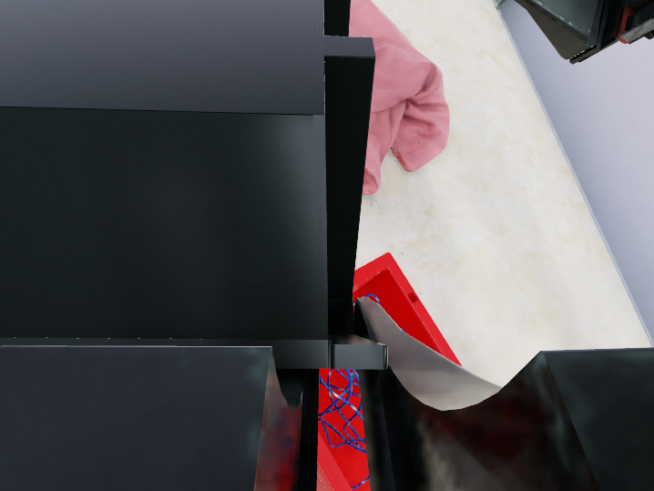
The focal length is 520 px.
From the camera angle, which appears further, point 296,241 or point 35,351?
point 296,241

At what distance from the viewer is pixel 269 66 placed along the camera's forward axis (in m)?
0.097

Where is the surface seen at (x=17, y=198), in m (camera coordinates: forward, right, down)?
(0.083, -0.049, -0.007)

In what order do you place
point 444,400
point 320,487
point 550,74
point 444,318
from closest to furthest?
1. point 444,400
2. point 320,487
3. point 444,318
4. point 550,74

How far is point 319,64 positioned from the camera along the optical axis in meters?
0.099

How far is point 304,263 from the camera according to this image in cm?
8.3

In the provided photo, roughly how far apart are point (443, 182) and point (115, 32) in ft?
1.493

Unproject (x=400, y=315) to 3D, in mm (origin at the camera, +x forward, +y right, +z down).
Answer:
(336, 47, 45)

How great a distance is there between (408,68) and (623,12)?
22.7 cm

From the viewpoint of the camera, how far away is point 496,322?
48.1cm

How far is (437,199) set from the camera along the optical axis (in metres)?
0.515

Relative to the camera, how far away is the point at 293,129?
0.280 feet

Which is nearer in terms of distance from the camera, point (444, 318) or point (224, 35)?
point (224, 35)

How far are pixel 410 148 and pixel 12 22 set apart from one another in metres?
0.443

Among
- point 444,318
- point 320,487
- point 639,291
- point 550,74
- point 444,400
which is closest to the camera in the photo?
point 444,400

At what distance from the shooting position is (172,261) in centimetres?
8.3

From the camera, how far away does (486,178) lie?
1.887ft

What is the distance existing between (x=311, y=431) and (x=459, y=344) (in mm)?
384

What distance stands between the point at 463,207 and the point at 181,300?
0.479 m

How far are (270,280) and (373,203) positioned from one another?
38.8cm

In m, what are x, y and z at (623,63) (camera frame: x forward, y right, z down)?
(0.702, 0.402, -0.247)

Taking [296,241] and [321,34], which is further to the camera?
[321,34]

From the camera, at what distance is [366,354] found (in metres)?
0.082
